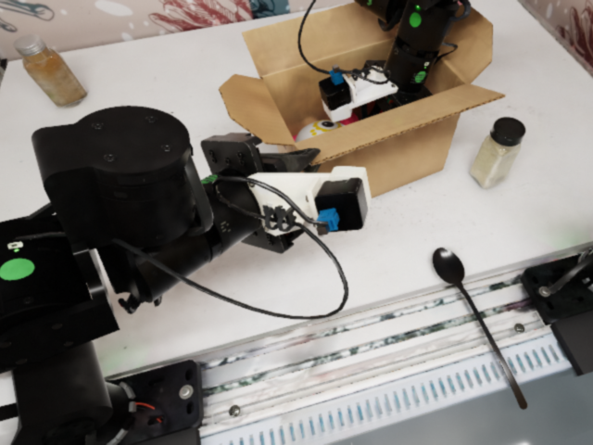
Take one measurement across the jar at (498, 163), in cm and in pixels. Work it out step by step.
True size ≈ 5.7 cm
Edge pixels: (477, 153), (510, 170)
Size in the image = √((510 - 477)² + (170 - 153)²) = 37 px
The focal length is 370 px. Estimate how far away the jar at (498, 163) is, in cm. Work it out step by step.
Distance = focal length × true size / size in the image = 370 × 5.7 / 37 = 57.0 cm
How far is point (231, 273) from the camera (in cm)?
51.0
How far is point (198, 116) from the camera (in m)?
0.675
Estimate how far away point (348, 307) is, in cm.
48.1
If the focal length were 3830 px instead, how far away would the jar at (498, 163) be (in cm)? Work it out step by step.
Distance = focal length × true size / size in the image = 3830 × 5.7 / 37 = 590.0 cm
